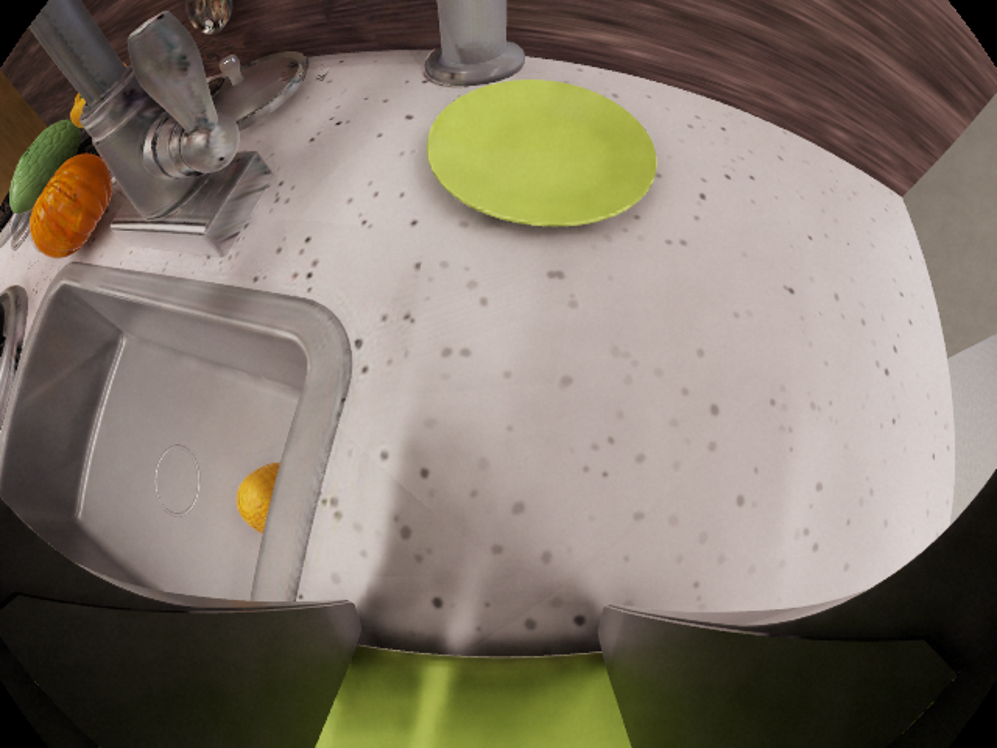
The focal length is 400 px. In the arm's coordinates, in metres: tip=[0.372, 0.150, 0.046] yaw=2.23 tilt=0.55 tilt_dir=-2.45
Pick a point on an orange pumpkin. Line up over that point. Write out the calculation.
Orange pumpkin: at (92, 184)
Where the gripper would land: (478, 618)
Gap right in the picture ≈ -0.214 m
Gap up in the picture ≈ 0.167 m
Picture right, in the arm's axes = (cos(yaw), sin(yaw)) = (cos(2.23), sin(2.23)) = (-0.612, 0.790)
Picture up, in the arm's axes = (-sin(yaw), cos(yaw)) = (-0.790, -0.612)
Move = gap right * picture right + gap up * picture up = -0.214 * (-0.612, 0.790) + 0.167 * (-0.790, -0.612) = (-0.001, -0.271) m
Target = tip + move = (0.372, 0.150) + (-0.001, -0.271) = (0.371, -0.121) m
Distance to move = sqrt((-0.001)^2 + (-0.271)^2) = 0.271 m
Already lined up (within 0.02 m)? 0.271 >= 0.02, so no
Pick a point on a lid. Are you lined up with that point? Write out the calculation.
Lid: at (279, 70)
Where the gripper would land: (478, 618)
Gap right in the picture ≈ -0.120 m
Gap up in the picture ≈ 0.246 m
Picture right, in the arm's axes = (cos(yaw), sin(yaw)) = (cos(2.23), sin(2.23)) = (-0.612, 0.790)
Picture up, in the arm's axes = (-sin(yaw), cos(yaw)) = (-0.790, -0.612)
Move = gap right * picture right + gap up * picture up = -0.120 * (-0.612, 0.790) + 0.246 * (-0.790, -0.612) = (-0.121, -0.245) m
Target = tip + move = (0.372, 0.150) + (-0.121, -0.245) = (0.251, -0.095) m
Distance to move = sqrt((-0.121)^2 + (-0.245)^2) = 0.273 m
Lined up (within 0.02 m)? 0.273 >= 0.02, so no
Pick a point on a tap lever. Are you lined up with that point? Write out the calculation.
Tap lever: at (173, 83)
Where the gripper would land: (478, 618)
Gap right in the picture ≈ -0.093 m
Gap up in the picture ≈ 0.139 m
Picture right, in the arm's axes = (cos(yaw), sin(yaw)) = (cos(2.23), sin(2.23)) = (-0.612, 0.790)
Picture up, in the arm's axes = (-sin(yaw), cos(yaw)) = (-0.790, -0.612)
Move = gap right * picture right + gap up * picture up = -0.093 * (-0.612, 0.790) + 0.139 * (-0.790, -0.612) = (-0.053, -0.159) m
Target = tip + move = (0.372, 0.150) + (-0.053, -0.159) = (0.319, -0.009) m
Distance to move = sqrt((-0.053)^2 + (-0.159)^2) = 0.168 m
Lined up (within 0.02 m)? 0.168 >= 0.02, so no
